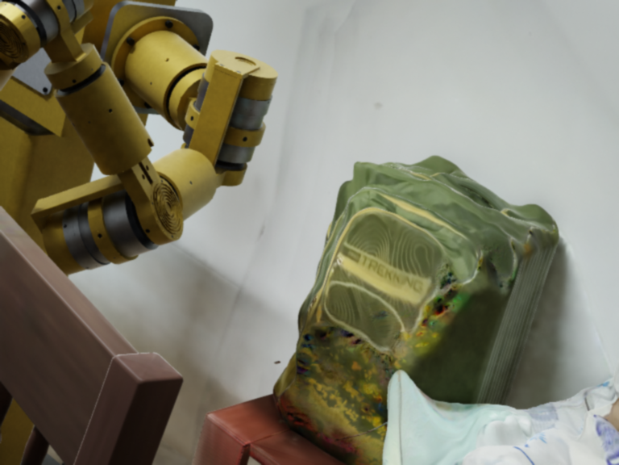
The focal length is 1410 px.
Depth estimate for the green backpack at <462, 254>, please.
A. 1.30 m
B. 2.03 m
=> B.
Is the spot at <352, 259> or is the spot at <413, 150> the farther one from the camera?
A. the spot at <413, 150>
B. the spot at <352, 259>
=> A.
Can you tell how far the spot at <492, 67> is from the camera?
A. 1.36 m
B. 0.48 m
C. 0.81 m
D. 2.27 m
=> D.
